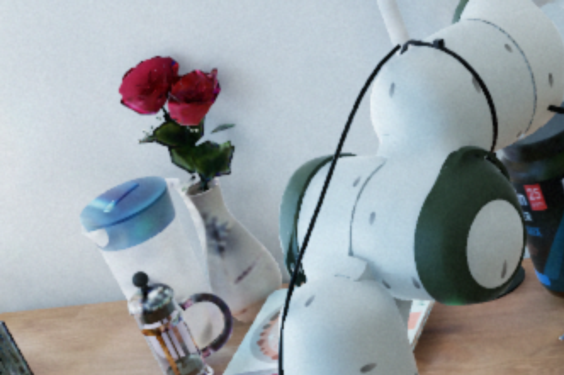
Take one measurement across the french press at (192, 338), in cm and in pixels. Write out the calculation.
True size ~ 12.2 cm
Endpoints: (154, 357), (232, 320)
Apparent size = sqrt((232 - 154)**2 + (357 - 320)**2) = 86 px
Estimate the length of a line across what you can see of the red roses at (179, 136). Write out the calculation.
True size ~ 17.7 cm
Endpoints: (162, 57), (190, 183)
Apparent size = sqrt((190 - 162)**2 + (183 - 57)**2) = 129 px
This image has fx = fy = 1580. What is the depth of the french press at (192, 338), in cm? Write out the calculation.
Depth = focal length * true size / apparent size = 1580 * 12.2 / 86 = 224.1 cm
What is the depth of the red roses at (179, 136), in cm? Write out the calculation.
Depth = focal length * true size / apparent size = 1580 * 17.7 / 129 = 216.8 cm
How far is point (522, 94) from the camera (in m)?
1.27
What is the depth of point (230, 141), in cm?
223.0
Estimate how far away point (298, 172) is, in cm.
129.5
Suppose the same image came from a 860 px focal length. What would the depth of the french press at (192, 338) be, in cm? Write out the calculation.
Depth = focal length * true size / apparent size = 860 * 12.2 / 86 = 122.0 cm
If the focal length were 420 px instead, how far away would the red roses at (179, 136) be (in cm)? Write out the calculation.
Depth = focal length * true size / apparent size = 420 * 17.7 / 129 = 57.6 cm
